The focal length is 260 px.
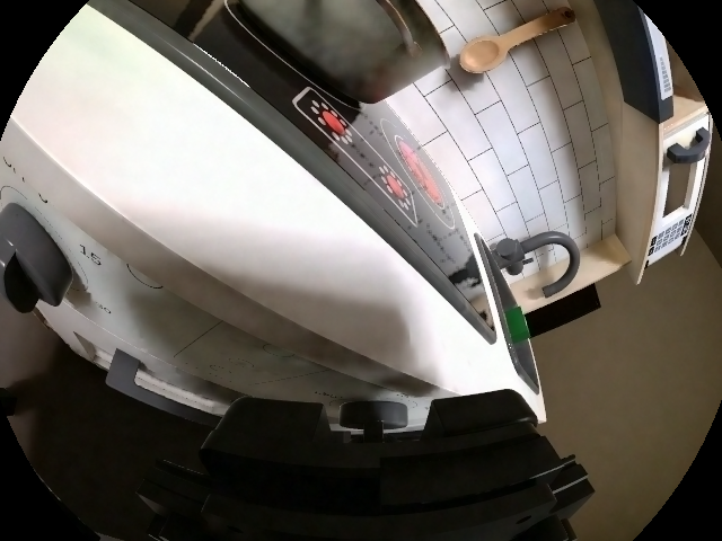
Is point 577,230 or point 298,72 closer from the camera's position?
point 298,72

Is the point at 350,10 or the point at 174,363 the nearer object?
the point at 350,10

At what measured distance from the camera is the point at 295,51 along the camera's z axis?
0.075 m

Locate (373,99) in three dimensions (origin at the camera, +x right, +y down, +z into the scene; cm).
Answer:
(0.7, -8.6, 11.4)

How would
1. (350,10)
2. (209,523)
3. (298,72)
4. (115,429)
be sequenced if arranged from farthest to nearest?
1. (115,429)
2. (298,72)
3. (350,10)
4. (209,523)

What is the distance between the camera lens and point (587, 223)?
1.093 feet

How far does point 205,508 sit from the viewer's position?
0.020m

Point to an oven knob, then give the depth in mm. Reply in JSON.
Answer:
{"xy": [389, 411], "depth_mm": 121}

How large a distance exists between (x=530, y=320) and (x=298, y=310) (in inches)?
72.34

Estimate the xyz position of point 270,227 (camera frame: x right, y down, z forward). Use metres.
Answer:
(-0.017, -0.008, 0.047)

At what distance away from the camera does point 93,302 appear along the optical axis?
0.066 meters

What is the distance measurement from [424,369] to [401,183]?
0.081 metres

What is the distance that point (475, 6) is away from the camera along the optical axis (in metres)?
0.144

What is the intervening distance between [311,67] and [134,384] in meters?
0.206

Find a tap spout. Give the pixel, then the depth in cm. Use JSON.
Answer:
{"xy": [527, 245], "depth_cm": 34.0}

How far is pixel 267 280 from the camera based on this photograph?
4.2 centimetres

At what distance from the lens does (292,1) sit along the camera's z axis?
0.057 meters

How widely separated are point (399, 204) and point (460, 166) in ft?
0.802

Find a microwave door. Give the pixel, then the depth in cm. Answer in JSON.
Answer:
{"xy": [659, 242], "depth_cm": 22.4}

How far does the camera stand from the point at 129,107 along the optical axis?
28 millimetres

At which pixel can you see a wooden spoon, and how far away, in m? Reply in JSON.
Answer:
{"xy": [480, 59], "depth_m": 0.175}
